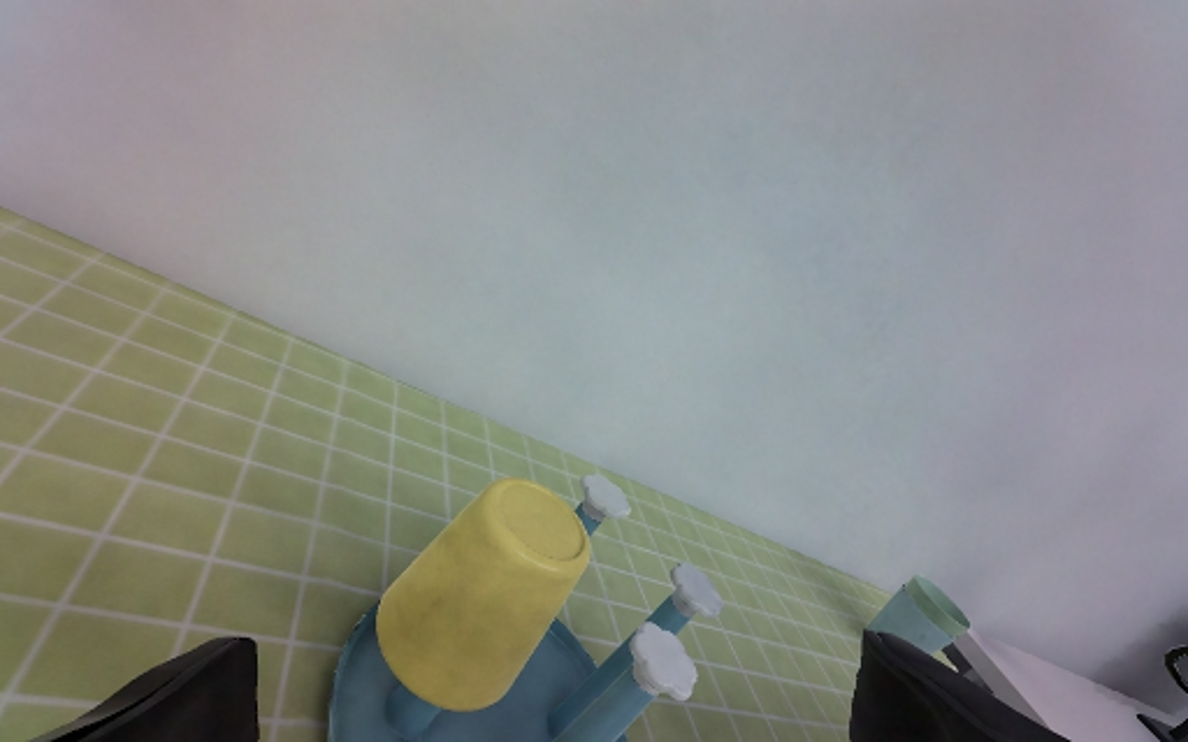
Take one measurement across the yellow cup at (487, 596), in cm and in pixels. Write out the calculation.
Physical size ≈ 6.5 cm
Opposite edges: (425, 549), (542, 637)
Size in the image = sqrt((542 - 425)^2 + (637 - 549)^2) = 146 px
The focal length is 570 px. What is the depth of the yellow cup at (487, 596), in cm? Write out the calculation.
Distance = focal length * physical size / size in the image = 570 * 6.5 / 146 = 25.4 cm
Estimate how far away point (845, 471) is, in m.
0.753
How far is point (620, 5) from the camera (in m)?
0.432
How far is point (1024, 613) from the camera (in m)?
1.057
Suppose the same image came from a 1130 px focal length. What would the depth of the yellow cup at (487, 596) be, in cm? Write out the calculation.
Distance = focal length * physical size / size in the image = 1130 * 6.5 / 146 = 50.3 cm
